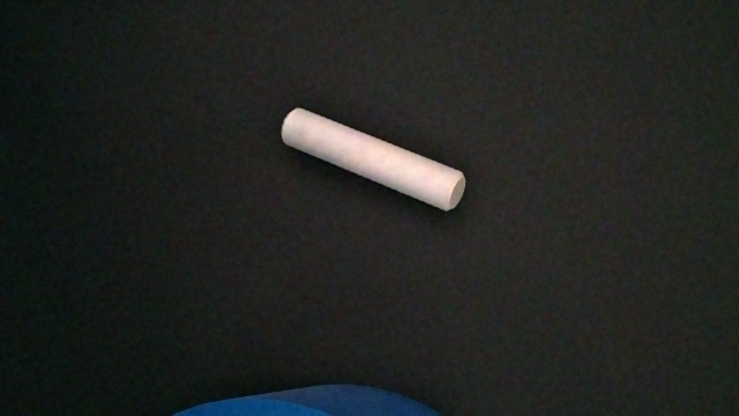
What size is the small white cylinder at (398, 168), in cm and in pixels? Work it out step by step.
Physical span ≈ 4.9 cm
Edges: (284, 120), (462, 195)
Span in the image = sqrt((462 - 284)^2 + (195 - 120)^2) = 193 px
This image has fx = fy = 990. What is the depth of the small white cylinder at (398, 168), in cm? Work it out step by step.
Depth = focal length * physical span / span in the image = 990 * 4.9 / 193 = 25.1 cm
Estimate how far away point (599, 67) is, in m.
0.230
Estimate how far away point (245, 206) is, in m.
0.262
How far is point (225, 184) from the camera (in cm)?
26.5
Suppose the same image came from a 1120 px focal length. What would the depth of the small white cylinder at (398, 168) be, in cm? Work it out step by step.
Depth = focal length * physical span / span in the image = 1120 * 4.9 / 193 = 28.4 cm
